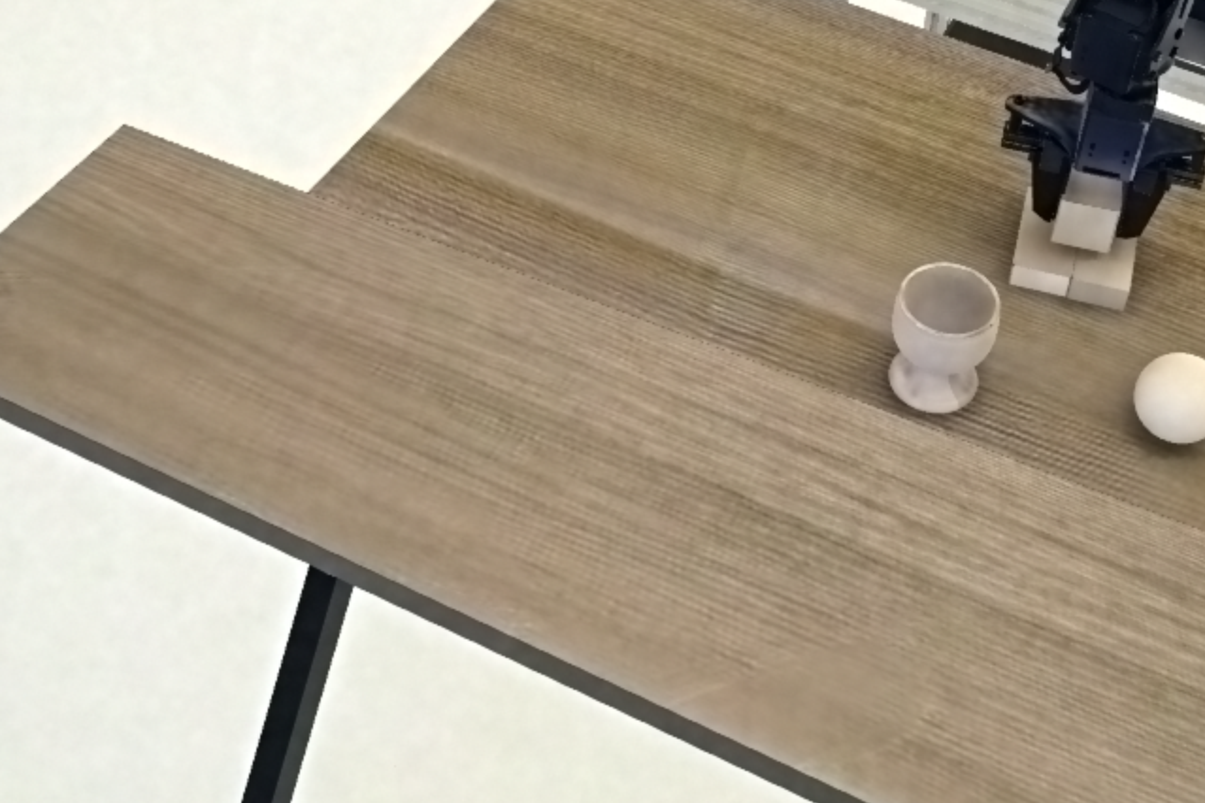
**Question:** Can I get the width of the cup at pixel (x=928, y=306) (meters)? Answer in JSON.
**Answer:** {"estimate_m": 0.046}

**Question:** Need depth of the ball from the camera. Measure in meters. Answer in JSON.
**Answer:** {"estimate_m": 0.858}

**Question:** How far is it from the cup at pixel (x=928, y=306) over to the ball at pixel (x=1179, y=400) (meters)? Answer in JSON.
**Answer:** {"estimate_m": 0.123}

**Question:** What is the length of the cup at pixel (x=928, y=306) at its widest or tallest, whichever is longer (meters)? Answer in JSON.
**Answer:** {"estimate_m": 0.071}

